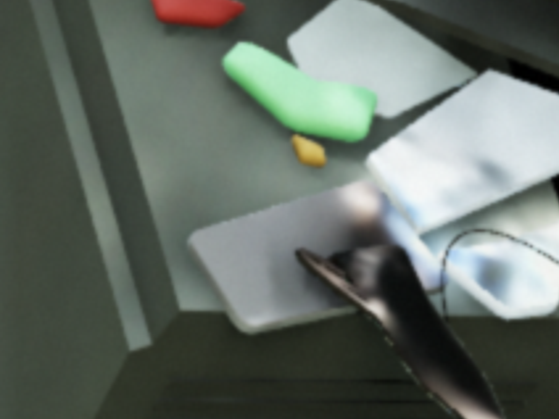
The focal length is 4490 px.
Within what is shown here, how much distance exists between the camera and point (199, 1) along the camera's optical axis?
2477 mm

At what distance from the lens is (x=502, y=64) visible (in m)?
2.549

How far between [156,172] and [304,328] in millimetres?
116

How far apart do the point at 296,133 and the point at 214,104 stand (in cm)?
4.8

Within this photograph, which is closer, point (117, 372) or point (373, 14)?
point (117, 372)

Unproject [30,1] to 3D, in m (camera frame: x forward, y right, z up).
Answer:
(2.501, -0.139, 0.116)

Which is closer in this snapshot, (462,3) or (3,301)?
(462,3)

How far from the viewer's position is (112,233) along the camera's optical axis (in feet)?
7.884

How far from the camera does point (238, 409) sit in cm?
242.3

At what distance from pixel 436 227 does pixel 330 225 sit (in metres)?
0.070

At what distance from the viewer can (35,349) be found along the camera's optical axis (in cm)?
248.0

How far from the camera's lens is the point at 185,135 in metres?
2.424

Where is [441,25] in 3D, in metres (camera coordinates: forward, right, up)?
(2.276, 0.082, 0.094)

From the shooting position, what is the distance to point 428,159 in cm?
246.6

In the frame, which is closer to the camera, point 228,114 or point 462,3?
point 462,3

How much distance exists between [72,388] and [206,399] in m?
0.076

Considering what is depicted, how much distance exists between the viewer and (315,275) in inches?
93.00
